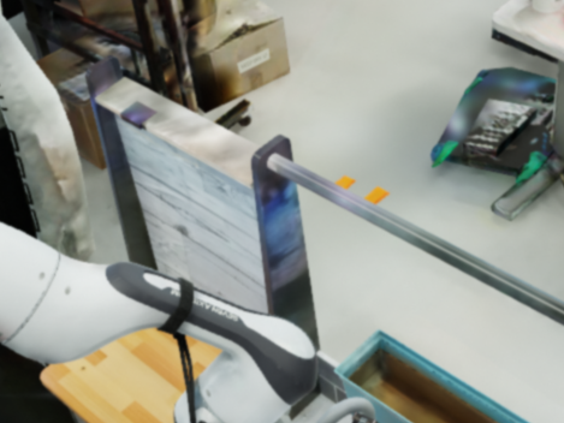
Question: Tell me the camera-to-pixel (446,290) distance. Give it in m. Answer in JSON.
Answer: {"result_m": 2.45}

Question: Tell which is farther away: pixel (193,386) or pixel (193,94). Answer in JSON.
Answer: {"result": "pixel (193,94)"}

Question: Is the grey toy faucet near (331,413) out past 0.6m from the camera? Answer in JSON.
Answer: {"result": true}

